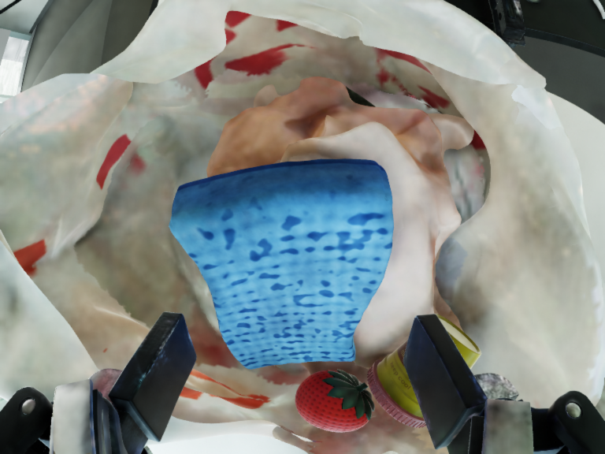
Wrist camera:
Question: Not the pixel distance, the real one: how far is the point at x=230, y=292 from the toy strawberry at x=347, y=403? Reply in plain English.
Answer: The toy strawberry at x=347, y=403 lies at a distance from the point at x=230, y=292 of about 91 mm.

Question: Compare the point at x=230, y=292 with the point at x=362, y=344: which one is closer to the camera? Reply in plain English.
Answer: Of the point at x=230, y=292 and the point at x=362, y=344, the camera is closer to the point at x=230, y=292.

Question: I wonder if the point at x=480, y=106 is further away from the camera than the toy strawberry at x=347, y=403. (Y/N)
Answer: N.

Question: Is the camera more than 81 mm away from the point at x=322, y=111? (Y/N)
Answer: Y.

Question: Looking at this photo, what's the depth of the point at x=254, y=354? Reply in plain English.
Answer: Measured from the camera, the point at x=254, y=354 is 128 mm away.

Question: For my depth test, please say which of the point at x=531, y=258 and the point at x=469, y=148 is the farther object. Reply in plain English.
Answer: Depth comparison of the point at x=531, y=258 and the point at x=469, y=148: the farther is the point at x=469, y=148.

